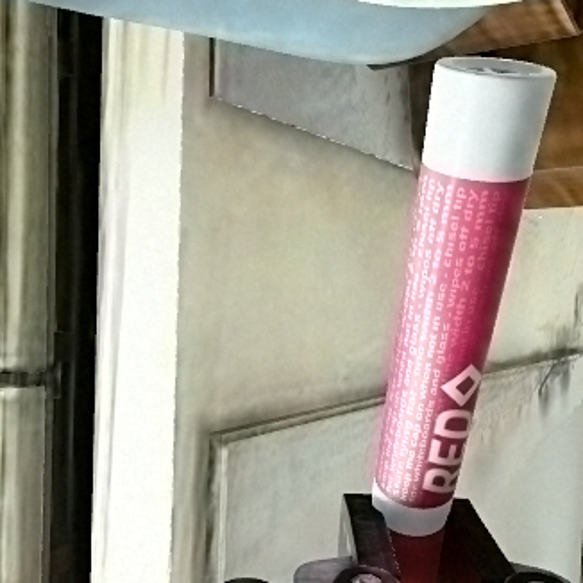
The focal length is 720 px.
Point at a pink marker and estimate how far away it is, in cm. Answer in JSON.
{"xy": [455, 211], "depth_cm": 11.7}
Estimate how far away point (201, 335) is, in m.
0.85
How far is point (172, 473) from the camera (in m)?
0.82
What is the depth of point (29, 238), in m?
0.92
